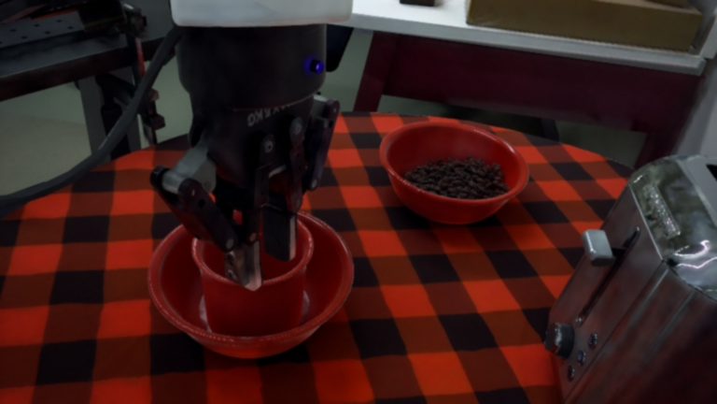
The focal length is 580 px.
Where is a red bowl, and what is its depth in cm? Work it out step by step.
Position in the image: (456, 137)
Edge pixels: (387, 172), (529, 172)
Apparent size = 529 − 387 = 142 px
Real size ≈ 15.5 cm
Distance from the camera = focal length × real size ÷ apparent size = 580 × 15.5 ÷ 142 = 63.3 cm
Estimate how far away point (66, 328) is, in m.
0.47
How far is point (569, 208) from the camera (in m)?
0.68
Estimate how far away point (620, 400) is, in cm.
38.3
